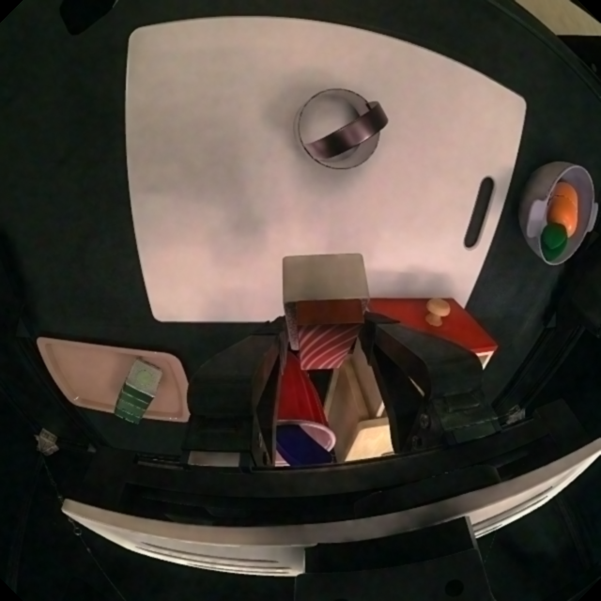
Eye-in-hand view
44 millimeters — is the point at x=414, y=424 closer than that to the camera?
No.
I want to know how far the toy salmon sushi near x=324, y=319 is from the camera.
About 101 millimeters.
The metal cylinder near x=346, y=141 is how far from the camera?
About 130 millimeters.
